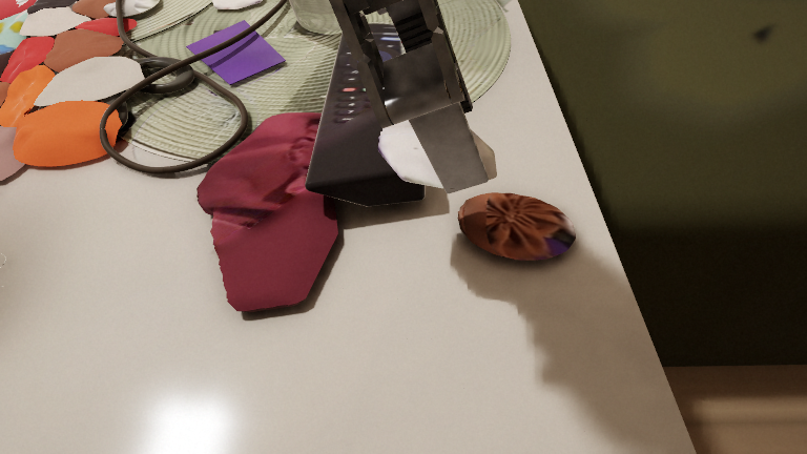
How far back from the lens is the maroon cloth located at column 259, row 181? 34.0 centimeters.
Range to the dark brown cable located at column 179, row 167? 36.3 centimeters.
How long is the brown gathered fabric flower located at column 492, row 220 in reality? 7.2 centimeters.
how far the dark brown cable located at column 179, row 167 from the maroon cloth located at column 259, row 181 6.8 centimeters.
